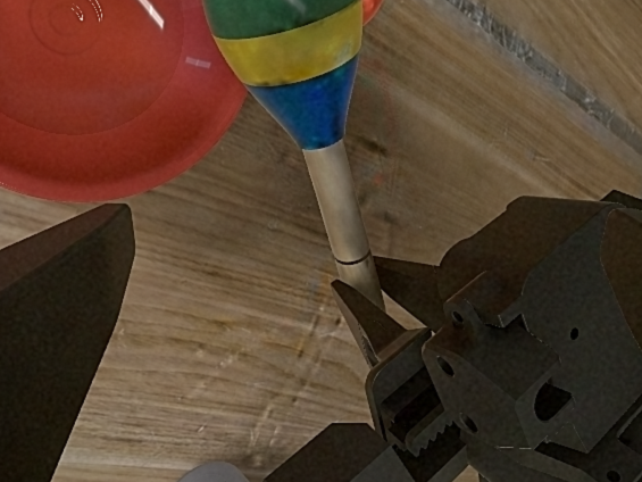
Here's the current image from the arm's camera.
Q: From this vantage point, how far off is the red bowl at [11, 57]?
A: 11.1 inches.
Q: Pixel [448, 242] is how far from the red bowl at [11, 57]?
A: 13.6 inches.
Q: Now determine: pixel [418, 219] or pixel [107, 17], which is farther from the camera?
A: Pixel [418, 219].
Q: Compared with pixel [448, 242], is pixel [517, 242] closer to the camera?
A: Yes.
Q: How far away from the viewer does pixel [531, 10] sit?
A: 19.3 inches.
